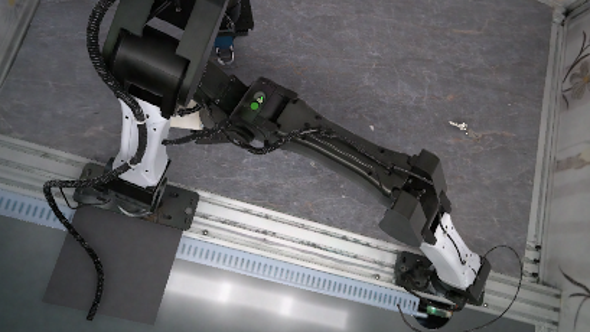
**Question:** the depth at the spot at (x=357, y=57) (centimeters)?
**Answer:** 94.8 centimeters

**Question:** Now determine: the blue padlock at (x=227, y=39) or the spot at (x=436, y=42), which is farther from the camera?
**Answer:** The spot at (x=436, y=42)

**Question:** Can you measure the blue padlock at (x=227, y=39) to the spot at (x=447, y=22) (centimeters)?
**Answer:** 53.6 centimeters

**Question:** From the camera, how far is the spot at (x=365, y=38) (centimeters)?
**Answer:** 96.1 centimeters

